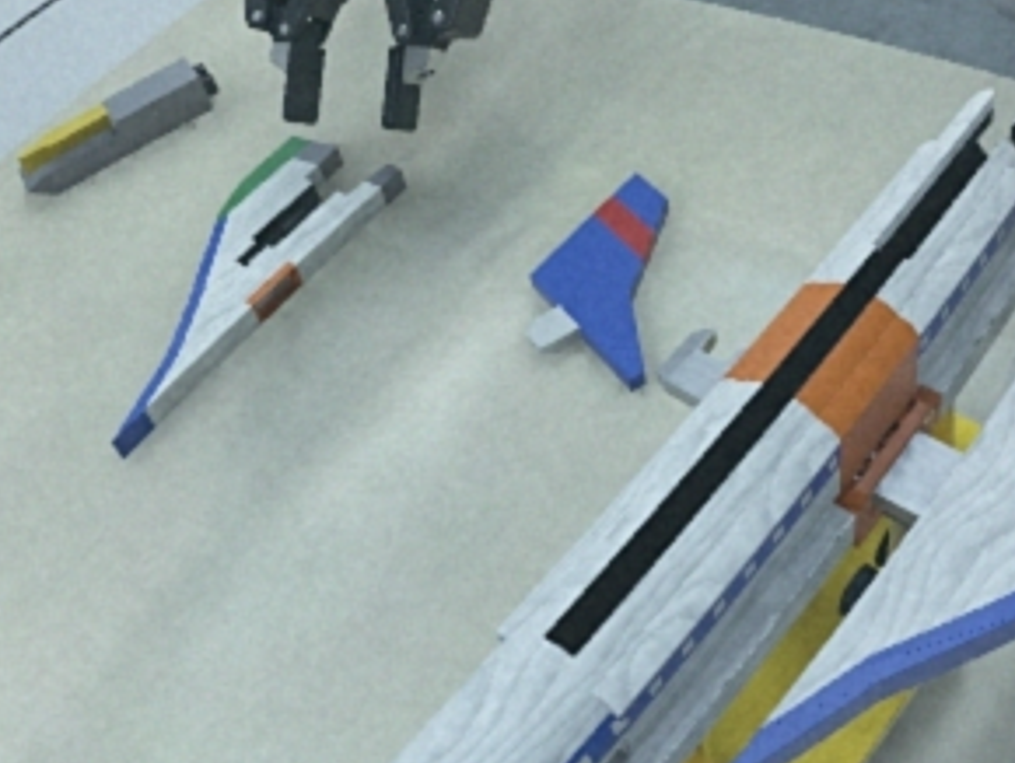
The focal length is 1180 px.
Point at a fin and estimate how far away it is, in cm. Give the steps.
Location: (575, 292)
Opposite edges: (536, 269), (640, 282)
Apparent span = sqrt((640 - 536)^2 + (282 - 269)^2) = 105 px
Physical span ≈ 4.8 cm
Depth = focal length * physical span / apparent span = 1180 * 4.8 / 105 = 53.9 cm
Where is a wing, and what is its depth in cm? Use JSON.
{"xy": [243, 246], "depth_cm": 56.8}
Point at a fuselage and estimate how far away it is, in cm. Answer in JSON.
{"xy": [533, 740], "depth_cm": 23.9}
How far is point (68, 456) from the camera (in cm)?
51.7
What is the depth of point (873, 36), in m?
2.107
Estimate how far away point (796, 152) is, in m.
0.553
